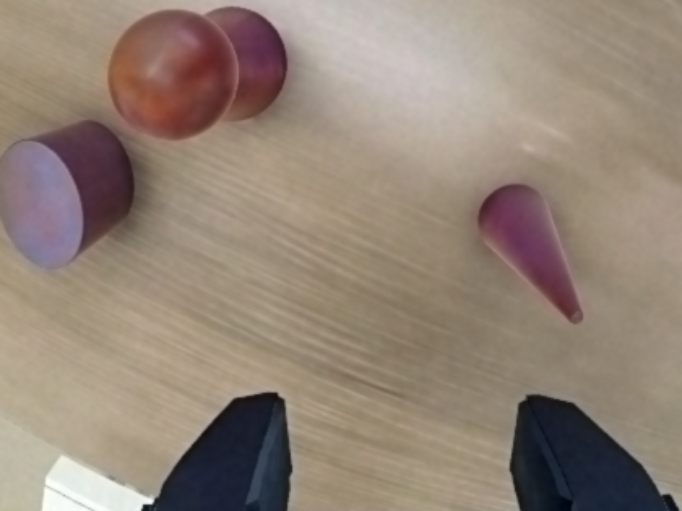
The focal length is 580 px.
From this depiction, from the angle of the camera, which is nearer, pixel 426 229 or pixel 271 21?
pixel 271 21

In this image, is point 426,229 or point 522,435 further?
point 426,229

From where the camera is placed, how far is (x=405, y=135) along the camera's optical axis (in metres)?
0.188

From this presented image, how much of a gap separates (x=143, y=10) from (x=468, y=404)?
19.1 centimetres

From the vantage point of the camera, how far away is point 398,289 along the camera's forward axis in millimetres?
209

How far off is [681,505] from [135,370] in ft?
0.879

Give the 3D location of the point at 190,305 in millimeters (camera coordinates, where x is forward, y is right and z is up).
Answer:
(219, -57, -20)

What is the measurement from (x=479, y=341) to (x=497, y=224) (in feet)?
0.185

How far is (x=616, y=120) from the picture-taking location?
7.08 inches

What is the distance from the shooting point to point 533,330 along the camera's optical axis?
21.1cm

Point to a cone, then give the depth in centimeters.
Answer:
(543, 261), 14.7 centimeters

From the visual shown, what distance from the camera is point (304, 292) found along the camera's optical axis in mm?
212

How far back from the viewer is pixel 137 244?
0.693ft

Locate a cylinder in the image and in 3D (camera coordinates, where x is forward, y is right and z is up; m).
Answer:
(83, 179), at (0.167, -0.080, 0.022)

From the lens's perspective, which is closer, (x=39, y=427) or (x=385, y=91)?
(x=385, y=91)

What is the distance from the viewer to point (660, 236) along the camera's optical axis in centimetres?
19.4

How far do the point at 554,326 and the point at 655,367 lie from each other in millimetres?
53

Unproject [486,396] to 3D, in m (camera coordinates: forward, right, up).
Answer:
(0.223, 0.057, -0.057)

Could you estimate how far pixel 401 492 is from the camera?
0.246 metres
